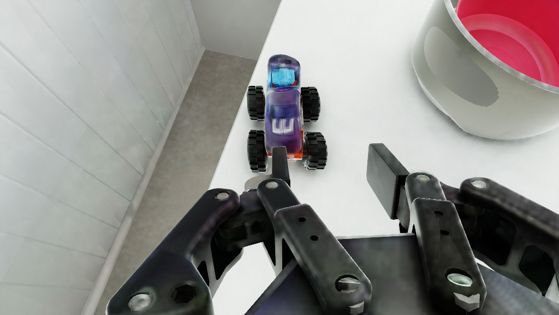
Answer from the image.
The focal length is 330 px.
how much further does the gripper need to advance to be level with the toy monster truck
5 cm
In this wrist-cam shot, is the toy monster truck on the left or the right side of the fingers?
left
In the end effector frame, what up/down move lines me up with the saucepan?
up 3 cm
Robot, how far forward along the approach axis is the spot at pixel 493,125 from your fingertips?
6 cm
